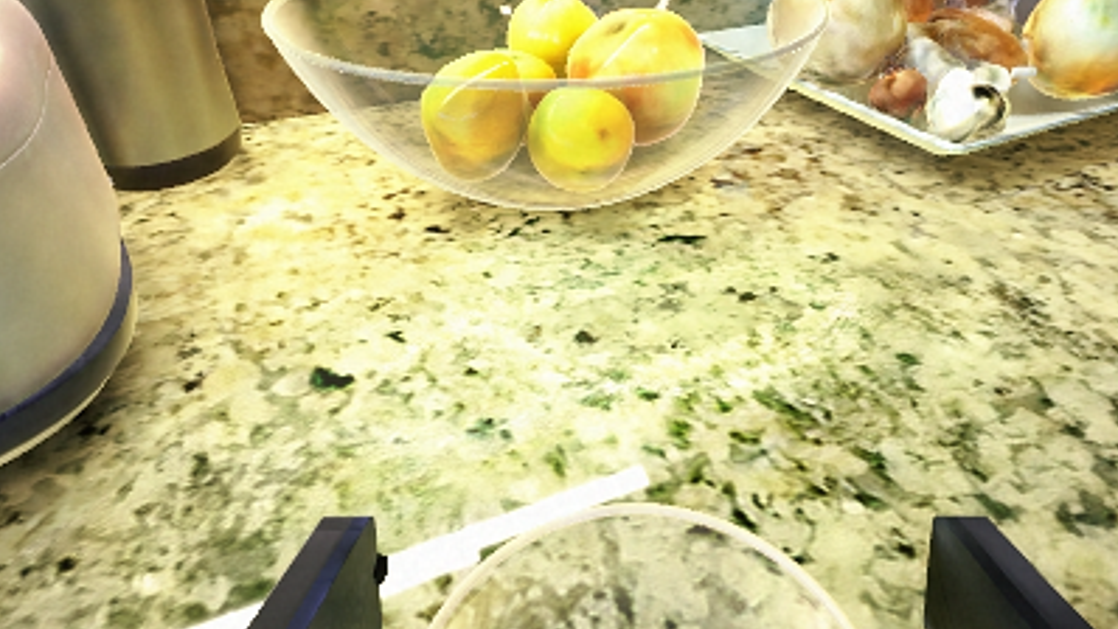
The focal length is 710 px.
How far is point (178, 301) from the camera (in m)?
0.323
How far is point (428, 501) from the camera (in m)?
0.233
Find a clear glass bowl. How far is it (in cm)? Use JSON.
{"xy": [380, 26], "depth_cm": 45.2}
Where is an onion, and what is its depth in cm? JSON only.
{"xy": [1102, 15], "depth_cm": 46.2}
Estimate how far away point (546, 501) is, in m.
0.233
